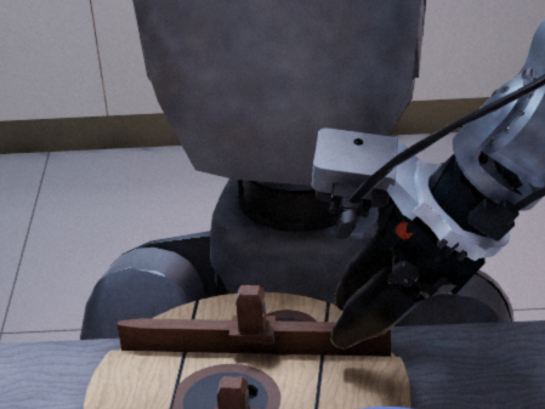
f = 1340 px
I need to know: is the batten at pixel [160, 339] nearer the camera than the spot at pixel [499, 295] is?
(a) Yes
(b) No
(a) Yes
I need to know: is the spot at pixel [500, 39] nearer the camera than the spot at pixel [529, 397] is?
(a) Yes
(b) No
(b) No
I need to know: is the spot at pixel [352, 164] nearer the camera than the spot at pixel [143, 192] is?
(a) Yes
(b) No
(a) Yes
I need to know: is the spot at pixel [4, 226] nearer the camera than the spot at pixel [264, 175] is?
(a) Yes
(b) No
(b) No
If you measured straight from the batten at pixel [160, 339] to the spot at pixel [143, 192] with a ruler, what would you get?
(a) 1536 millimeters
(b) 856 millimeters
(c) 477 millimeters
(a) 1536 millimeters
